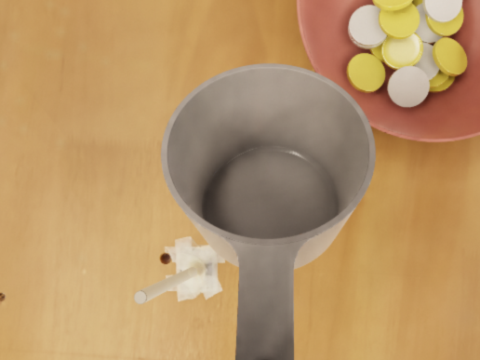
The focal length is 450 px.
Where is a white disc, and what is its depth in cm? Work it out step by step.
Position in the image: (414, 79)
Opposite edges: (388, 86), (429, 86)
Size in the image = 429 - 388 = 41 px
Actual size ~ 2.9 cm
Distance = focal length * actual size / size in the image = 450 * 2.9 / 41 = 31.8 cm
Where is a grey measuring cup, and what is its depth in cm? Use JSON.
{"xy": [297, 140], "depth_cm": 23.7}
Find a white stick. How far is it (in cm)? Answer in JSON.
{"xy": [185, 275], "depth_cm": 31.7}
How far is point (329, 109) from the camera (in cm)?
20.6
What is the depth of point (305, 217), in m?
0.228
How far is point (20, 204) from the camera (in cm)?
34.5
